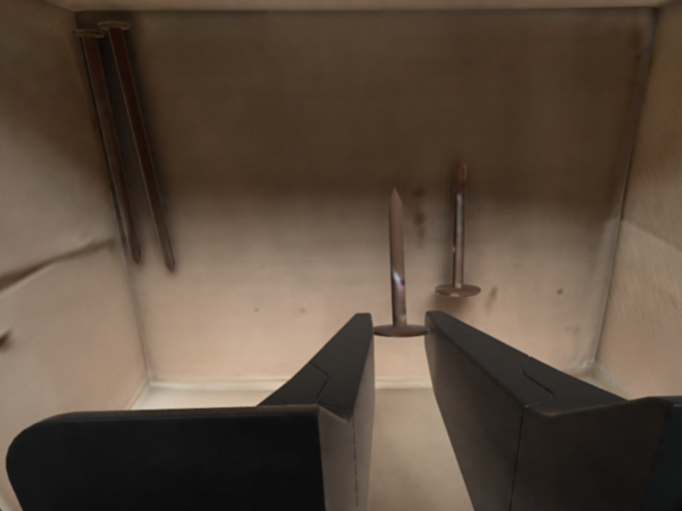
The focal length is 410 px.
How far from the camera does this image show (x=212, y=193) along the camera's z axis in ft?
0.457

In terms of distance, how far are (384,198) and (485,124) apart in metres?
0.038

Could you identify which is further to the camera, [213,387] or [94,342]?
[213,387]

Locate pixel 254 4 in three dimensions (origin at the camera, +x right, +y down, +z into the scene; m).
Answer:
(-0.024, -0.069, 0.117)

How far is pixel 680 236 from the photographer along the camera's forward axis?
11.6 cm

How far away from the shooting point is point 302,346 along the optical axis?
0.514 feet

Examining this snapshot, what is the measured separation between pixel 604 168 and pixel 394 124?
0.228 ft

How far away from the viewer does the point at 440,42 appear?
12.4 centimetres

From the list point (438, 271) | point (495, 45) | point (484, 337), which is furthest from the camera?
point (438, 271)

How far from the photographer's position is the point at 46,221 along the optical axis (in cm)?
11.2

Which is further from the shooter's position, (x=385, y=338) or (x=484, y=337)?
(x=385, y=338)

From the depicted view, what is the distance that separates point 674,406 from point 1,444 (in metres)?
0.132

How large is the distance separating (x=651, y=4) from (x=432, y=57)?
0.061 m

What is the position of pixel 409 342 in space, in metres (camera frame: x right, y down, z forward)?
(0.026, 0.033, 0.155)

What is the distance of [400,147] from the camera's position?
0.439 feet

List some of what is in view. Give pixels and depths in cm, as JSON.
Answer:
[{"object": "brown rusty nail", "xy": [458, 256], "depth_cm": 13.7}, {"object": "rusty nails", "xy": [145, 160], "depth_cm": 13.2}]

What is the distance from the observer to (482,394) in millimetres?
69

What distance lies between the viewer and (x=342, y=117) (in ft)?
0.430
